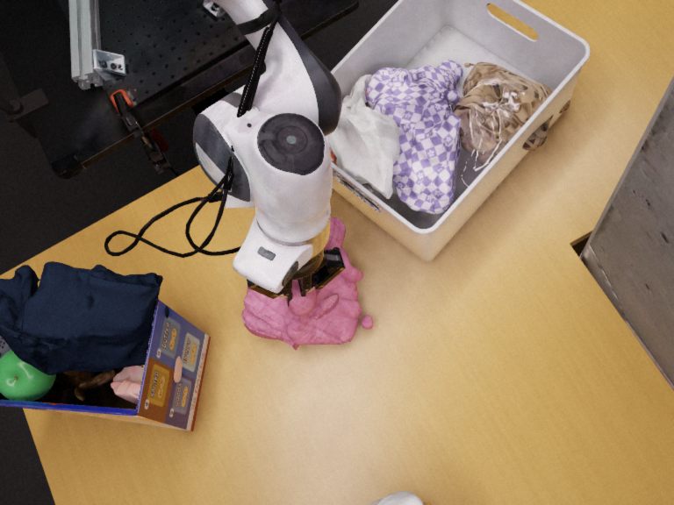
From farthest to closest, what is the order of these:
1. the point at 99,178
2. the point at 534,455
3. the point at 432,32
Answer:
the point at 99,178, the point at 432,32, the point at 534,455

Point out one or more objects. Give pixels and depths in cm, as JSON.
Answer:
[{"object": "dark blue cloth", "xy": [82, 316], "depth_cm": 90.7}]

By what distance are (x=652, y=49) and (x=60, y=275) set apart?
3.285 feet

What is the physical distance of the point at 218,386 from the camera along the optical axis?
3.723 ft

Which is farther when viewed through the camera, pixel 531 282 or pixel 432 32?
pixel 432 32

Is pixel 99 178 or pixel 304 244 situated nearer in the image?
pixel 304 244

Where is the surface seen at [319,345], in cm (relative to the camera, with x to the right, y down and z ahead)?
(-2.9, 14.9, 112.9)

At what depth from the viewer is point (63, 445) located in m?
1.146

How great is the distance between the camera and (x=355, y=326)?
111.0 centimetres

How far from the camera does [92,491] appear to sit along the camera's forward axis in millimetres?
1115

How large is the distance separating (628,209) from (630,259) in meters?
0.102

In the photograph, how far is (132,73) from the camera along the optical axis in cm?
123.6

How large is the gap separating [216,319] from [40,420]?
331 millimetres

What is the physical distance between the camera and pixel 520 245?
112.7 cm

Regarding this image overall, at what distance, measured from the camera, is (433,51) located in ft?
4.129

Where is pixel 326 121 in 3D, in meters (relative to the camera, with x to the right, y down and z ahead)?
(-0.012, -0.151, 0.817)

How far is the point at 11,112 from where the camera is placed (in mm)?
1245

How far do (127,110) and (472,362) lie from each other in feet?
2.258
